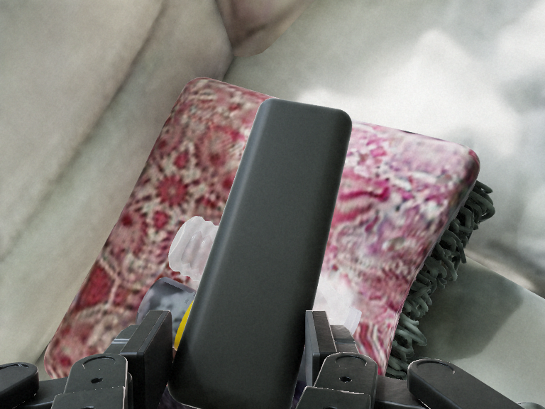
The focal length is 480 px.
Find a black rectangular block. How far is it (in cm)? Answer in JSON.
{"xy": [253, 275], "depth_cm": 16.0}
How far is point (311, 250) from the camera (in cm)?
16.3
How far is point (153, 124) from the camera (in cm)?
61.1
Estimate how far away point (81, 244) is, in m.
0.576
